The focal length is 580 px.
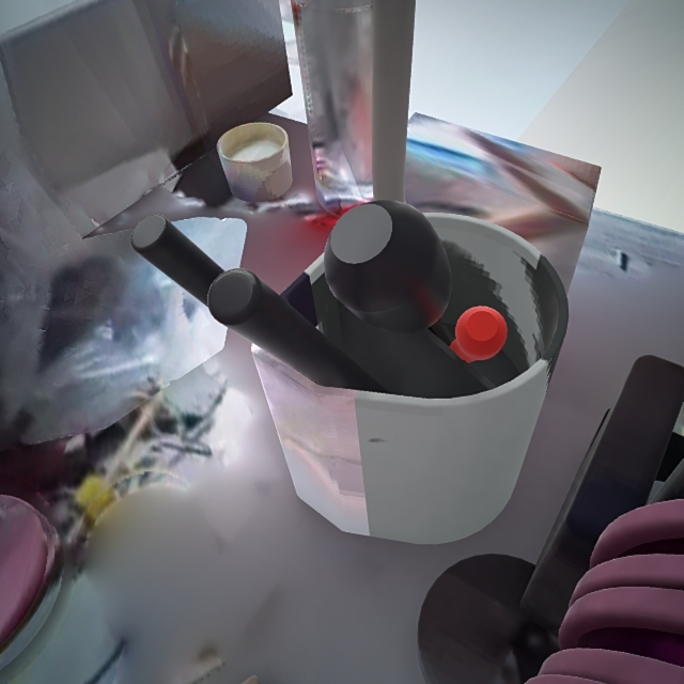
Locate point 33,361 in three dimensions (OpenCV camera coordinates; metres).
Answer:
(-0.169, 0.011, 0.321)

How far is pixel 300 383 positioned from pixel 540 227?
0.434 ft

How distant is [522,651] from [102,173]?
41.4cm

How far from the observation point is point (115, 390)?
0.341m

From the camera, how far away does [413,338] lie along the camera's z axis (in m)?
0.219

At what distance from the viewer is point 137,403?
0.341 m

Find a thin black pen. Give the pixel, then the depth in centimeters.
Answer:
(159,231), 15.2 centimeters

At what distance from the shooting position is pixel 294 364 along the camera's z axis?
0.551 ft

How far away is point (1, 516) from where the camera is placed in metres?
0.293

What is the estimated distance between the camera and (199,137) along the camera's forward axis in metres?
0.501

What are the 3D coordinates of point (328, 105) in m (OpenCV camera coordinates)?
(-0.009, -0.152, 0.375)

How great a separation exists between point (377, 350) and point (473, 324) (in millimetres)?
102

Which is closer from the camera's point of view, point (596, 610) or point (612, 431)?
point (596, 610)

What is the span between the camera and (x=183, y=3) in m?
0.434

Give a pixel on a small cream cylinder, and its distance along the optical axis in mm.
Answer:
(257,146), 475 mm

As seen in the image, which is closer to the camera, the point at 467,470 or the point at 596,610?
the point at 596,610

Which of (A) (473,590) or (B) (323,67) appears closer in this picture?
(A) (473,590)

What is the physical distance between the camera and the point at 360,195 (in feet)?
1.388

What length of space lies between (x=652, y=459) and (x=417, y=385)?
0.091 meters

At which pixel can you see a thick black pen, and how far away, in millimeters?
(253, 314), 132 millimeters
